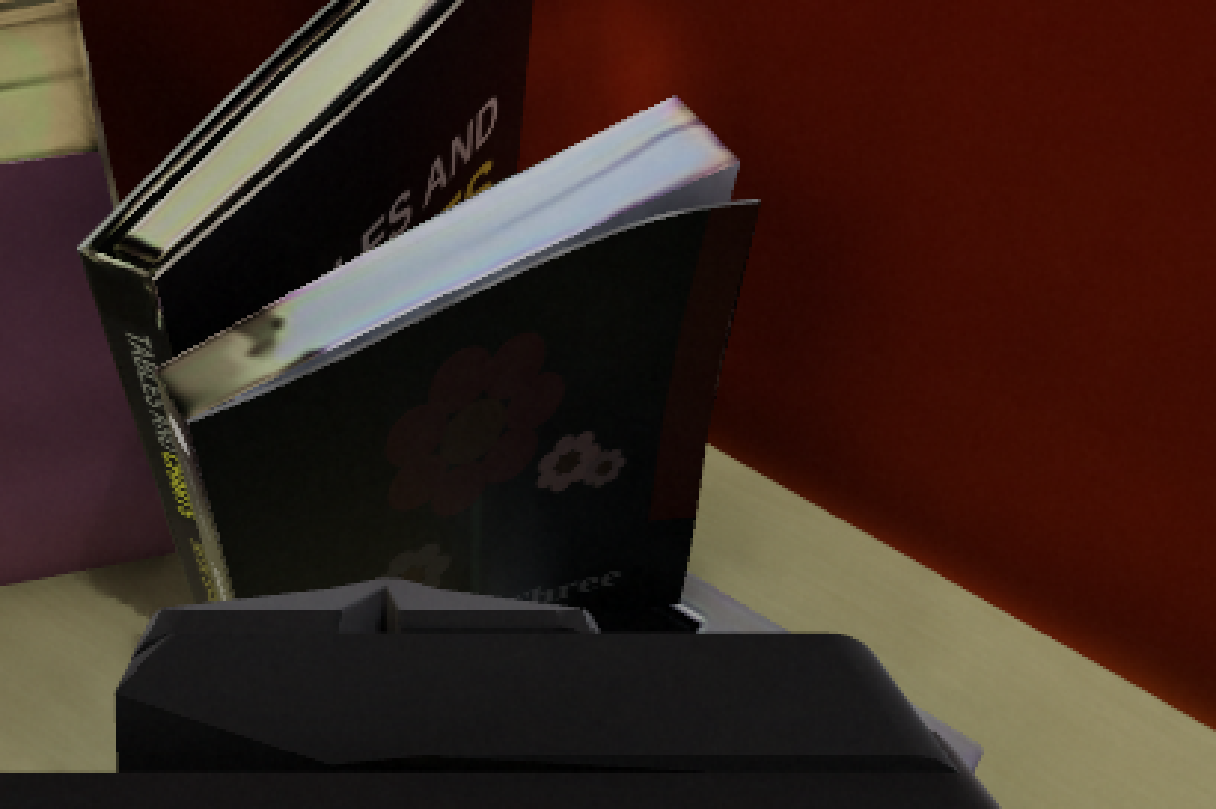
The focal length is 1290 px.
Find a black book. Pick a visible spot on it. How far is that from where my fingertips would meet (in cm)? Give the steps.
Where the fingertips would meet: at (391, 619), depth ~ 20.1 cm
Black book: at (402, 444), depth ~ 31.1 cm
Ahead = object depth - fingertip depth = 31.1 - 20.1 = 11.0 cm
Right of the fingertips ~ 0.0 cm
Down from the fingertips ~ -2.5 cm
Straight-line distance = sqrt(ahead**2 + right**2 + down**2) = sqrt(11.0**2 + 0.0**2 + (-2.5)**2) = 11.3 cm
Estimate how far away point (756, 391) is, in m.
0.466
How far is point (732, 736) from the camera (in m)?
0.105
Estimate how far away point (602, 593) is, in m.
0.436
